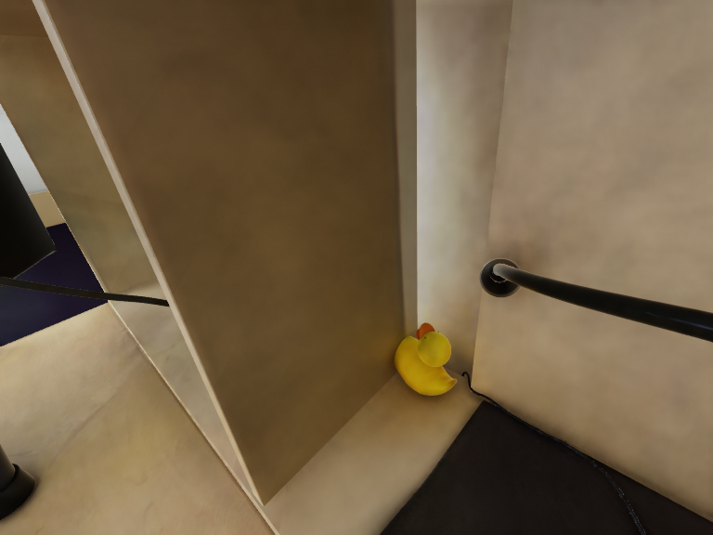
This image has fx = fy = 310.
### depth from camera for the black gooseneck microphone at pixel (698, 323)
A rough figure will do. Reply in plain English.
Close to 8 cm.

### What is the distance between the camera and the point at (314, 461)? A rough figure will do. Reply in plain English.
It's about 32 cm away.

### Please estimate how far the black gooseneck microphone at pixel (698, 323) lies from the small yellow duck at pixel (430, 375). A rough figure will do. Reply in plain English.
roughly 30 cm

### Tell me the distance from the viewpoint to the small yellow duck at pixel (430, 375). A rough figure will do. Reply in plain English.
About 36 cm.

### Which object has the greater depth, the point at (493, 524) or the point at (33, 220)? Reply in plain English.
The point at (33, 220) sits farther back.

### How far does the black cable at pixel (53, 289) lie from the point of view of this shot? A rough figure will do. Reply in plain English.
Looks like 25 cm.

